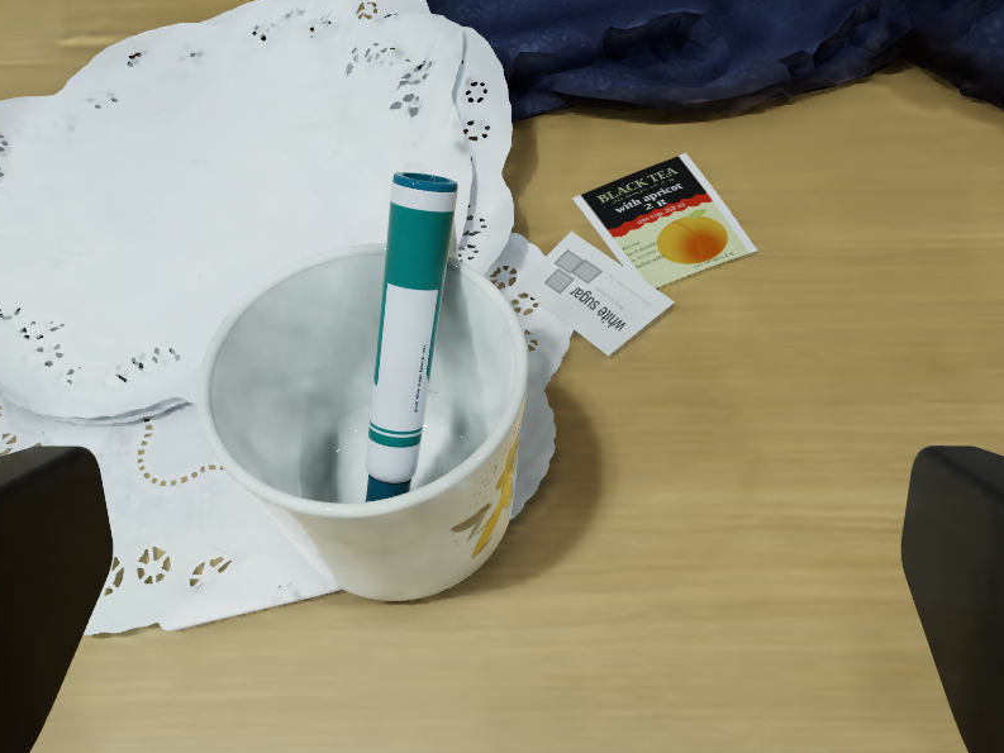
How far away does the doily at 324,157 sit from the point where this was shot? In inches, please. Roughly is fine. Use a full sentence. As far as I can tell, the doily at 324,157 is 18 inches from the camera.
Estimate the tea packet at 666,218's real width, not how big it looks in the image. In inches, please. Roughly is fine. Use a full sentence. To fit around the tea packet at 666,218, the fingers should spread 2 inches.
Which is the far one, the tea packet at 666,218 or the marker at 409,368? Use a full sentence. Between the marker at 409,368 and the tea packet at 666,218, the one that lies farther from the camera is the tea packet.
